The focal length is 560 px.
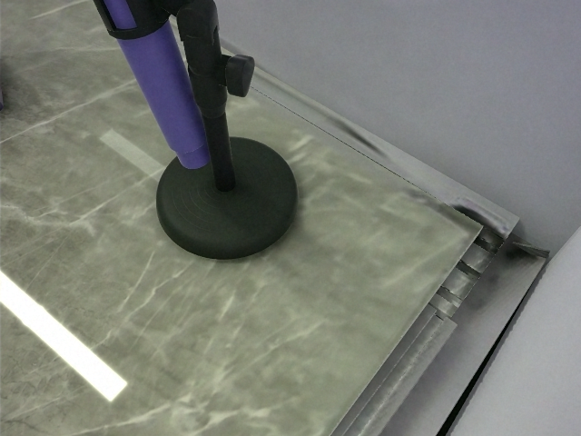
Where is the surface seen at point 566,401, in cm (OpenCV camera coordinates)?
(8.5, 5.7, 17.1)

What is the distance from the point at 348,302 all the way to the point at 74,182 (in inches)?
10.02

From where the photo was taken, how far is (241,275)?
0.43 m

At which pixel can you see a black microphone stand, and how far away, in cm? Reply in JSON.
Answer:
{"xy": [222, 211], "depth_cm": 44.0}

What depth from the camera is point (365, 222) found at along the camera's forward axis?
460 mm

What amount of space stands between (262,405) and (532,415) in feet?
0.70

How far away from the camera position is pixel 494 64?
0.39 m

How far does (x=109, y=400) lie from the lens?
38.0cm

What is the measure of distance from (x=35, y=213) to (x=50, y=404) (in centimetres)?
16.2

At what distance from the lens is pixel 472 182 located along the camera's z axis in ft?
1.60

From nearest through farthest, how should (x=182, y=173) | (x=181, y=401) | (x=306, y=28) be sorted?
(x=181, y=401) → (x=182, y=173) → (x=306, y=28)

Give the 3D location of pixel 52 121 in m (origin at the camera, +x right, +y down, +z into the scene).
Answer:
(-0.221, -0.090, 0.516)

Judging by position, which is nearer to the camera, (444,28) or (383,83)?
(444,28)

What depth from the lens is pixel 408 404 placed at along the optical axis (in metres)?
0.41

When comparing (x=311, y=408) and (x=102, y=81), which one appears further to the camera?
(x=102, y=81)

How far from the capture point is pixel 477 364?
16.95 inches

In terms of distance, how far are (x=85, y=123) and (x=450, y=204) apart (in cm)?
34.0

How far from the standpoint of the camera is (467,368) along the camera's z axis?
1.407 ft
